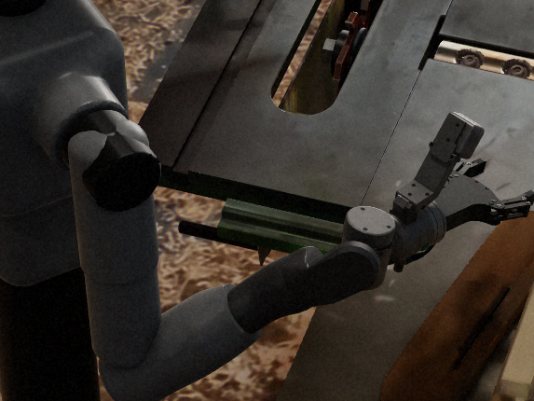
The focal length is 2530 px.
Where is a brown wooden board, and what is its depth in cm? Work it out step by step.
Pixel: (468, 312)
Opposite edges: (441, 298), (501, 338)
Apparent size = sqrt((501 - 441)**2 + (338 - 298)**2) = 72 px
Actual size ~ 9.1 cm
Depth = focal length * actual size / apparent size = 2530 * 9.1 / 72 = 319.8 cm
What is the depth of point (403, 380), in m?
2.990
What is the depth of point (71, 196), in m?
3.008
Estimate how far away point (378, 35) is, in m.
3.459
